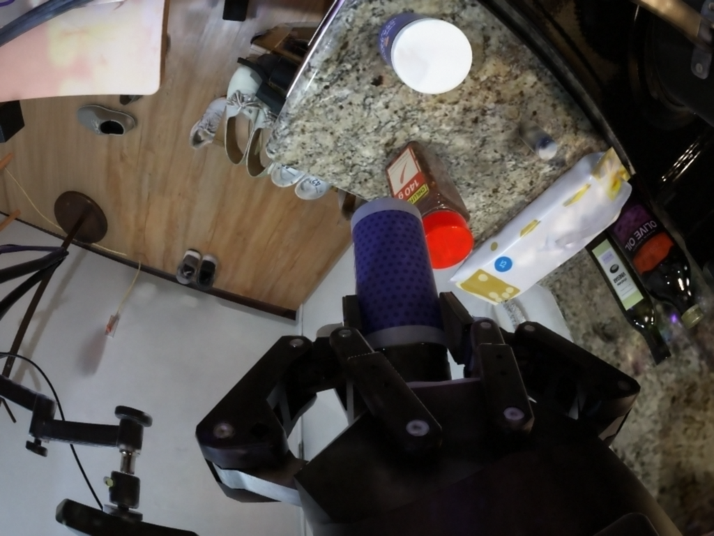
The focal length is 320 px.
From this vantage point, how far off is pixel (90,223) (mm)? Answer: 1317mm
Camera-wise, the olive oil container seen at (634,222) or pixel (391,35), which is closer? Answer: pixel (391,35)
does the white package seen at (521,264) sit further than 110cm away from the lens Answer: no
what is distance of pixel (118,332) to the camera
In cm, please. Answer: 132.8cm
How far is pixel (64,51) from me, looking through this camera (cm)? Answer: 24.3cm
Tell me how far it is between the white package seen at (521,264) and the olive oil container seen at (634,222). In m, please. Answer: 0.206m
